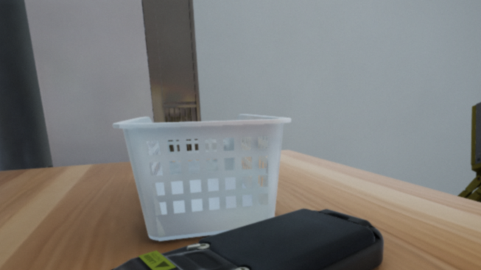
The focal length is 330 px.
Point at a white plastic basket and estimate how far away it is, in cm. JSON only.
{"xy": [176, 210], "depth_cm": 31.0}
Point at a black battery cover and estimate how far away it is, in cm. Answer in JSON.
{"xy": [285, 235], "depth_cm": 18.7}
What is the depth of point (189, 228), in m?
0.24
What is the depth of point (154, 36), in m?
0.69
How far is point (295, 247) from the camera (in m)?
0.17
